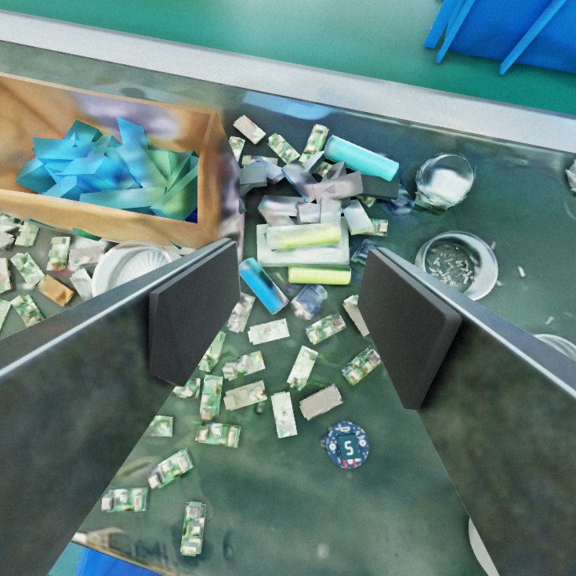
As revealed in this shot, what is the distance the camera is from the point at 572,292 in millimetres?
157

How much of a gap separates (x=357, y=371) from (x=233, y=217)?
0.517ft

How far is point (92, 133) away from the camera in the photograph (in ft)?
0.524

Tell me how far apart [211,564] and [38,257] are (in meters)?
0.292

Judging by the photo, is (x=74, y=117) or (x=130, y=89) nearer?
(x=74, y=117)

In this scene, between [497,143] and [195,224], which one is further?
[497,143]

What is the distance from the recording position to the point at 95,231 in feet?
0.482

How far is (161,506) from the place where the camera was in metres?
0.155

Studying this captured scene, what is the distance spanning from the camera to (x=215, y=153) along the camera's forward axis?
0.419 feet

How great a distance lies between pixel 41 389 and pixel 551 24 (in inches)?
16.36

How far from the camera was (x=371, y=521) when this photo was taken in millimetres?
146

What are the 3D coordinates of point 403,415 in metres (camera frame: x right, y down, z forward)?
(0.091, 0.099, 0.153)

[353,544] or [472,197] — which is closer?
[353,544]

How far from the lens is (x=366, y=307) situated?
0.081 meters

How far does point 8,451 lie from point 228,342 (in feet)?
0.484

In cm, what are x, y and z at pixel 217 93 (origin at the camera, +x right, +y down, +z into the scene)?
(-7.2, -20.2, 19.7)

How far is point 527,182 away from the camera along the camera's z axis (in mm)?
169
